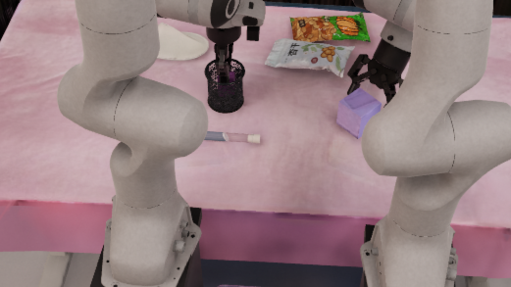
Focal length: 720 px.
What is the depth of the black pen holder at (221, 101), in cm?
162.5
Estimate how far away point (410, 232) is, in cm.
124.2
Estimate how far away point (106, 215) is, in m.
1.497
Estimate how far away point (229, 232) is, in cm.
152.6
